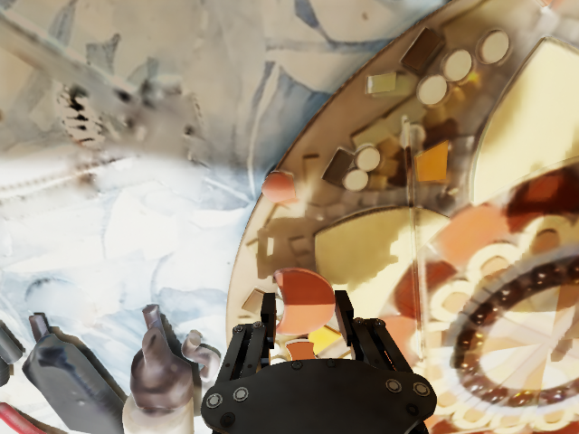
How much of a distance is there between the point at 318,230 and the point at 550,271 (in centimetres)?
17.3

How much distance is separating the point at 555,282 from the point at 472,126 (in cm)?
14.1

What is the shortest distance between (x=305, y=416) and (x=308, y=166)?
0.408 feet

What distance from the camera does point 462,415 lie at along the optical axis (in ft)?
0.84

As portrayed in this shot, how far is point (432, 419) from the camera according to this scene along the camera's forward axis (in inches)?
10.15

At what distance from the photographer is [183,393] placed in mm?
216

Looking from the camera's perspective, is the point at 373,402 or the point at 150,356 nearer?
the point at 373,402

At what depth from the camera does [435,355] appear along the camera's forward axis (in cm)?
22.9

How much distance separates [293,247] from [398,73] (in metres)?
0.12

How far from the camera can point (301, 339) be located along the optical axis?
21.9 centimetres

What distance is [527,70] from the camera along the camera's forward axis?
5.91 inches

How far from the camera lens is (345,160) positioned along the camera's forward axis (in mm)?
166

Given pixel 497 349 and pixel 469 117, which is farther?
pixel 497 349

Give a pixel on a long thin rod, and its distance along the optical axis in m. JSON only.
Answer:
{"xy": [416, 277], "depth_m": 0.193}

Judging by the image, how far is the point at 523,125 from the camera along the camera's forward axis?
0.16 m

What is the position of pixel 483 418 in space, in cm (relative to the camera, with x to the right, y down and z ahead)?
(18.0, 18.7, 25.9)

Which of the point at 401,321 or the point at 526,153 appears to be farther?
the point at 401,321

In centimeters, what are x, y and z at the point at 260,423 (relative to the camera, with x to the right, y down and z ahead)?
(-1.0, 7.4, 9.9)
